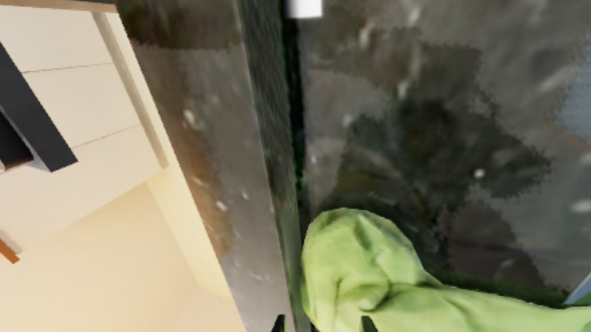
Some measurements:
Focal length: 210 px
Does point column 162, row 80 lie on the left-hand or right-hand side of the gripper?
left
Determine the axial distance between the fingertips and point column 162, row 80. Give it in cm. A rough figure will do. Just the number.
1
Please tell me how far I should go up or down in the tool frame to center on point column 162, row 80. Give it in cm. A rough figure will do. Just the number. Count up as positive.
11
